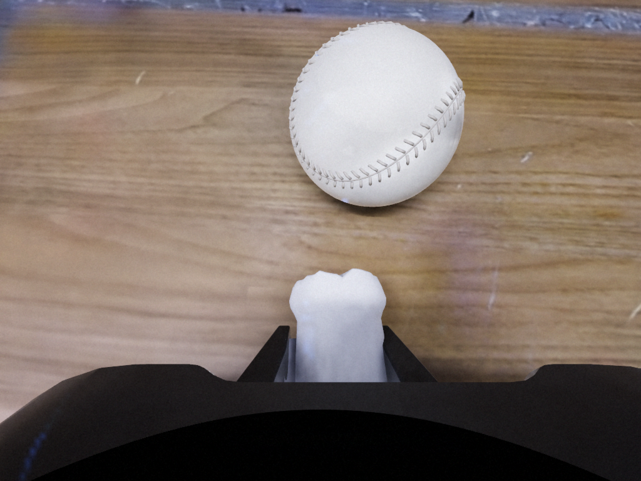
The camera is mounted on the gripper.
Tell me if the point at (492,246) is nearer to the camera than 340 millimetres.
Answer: Yes
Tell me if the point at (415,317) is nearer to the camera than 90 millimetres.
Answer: No
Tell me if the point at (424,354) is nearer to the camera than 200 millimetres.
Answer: Yes
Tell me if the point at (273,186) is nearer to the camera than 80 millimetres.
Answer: No
